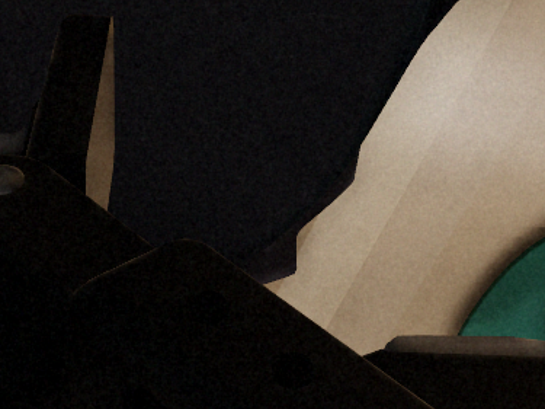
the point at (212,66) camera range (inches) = 11
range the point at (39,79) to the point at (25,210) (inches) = 7
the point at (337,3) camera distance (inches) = 11
